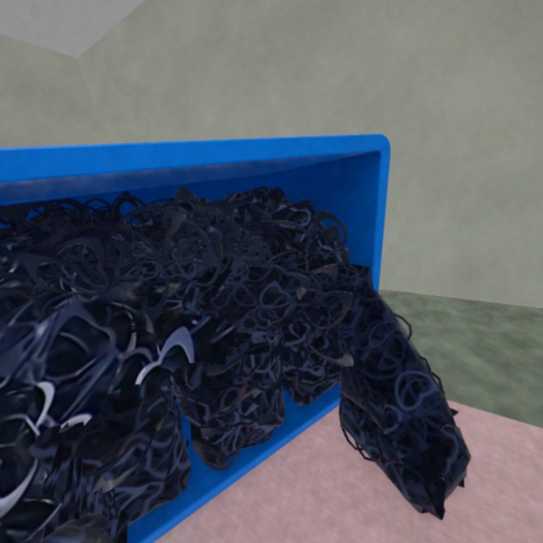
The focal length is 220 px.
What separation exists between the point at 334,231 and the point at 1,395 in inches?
15.15

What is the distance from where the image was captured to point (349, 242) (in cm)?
38.1

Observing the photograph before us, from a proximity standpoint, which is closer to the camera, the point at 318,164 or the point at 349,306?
the point at 349,306

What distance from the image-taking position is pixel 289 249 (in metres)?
0.350

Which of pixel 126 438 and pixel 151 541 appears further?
pixel 151 541

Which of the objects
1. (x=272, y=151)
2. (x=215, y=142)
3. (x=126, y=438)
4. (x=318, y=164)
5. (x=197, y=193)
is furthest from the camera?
(x=197, y=193)

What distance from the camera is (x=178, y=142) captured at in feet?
0.574

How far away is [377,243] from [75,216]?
17.73 inches

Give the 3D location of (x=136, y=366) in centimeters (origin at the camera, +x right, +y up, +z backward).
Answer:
(-14.6, -10.2, -23.4)

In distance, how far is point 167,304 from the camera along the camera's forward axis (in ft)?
0.880

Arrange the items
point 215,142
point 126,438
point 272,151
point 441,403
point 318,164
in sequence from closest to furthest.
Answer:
1. point 215,142
2. point 272,151
3. point 126,438
4. point 441,403
5. point 318,164

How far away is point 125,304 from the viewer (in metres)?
0.256

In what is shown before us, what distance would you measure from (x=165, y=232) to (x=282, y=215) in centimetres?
20.2

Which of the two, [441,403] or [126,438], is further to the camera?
[441,403]

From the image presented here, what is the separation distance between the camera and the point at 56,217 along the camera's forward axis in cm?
28.5

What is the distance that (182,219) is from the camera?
0.842 ft

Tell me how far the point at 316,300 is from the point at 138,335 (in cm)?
22.6

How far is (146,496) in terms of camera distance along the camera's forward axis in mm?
283

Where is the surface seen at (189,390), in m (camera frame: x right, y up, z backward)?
(-0.103, -0.150, -0.272)

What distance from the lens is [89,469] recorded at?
9.01 inches

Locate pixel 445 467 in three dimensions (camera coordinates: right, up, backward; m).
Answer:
(0.219, -0.248, -0.273)

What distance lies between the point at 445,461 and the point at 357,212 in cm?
35.6
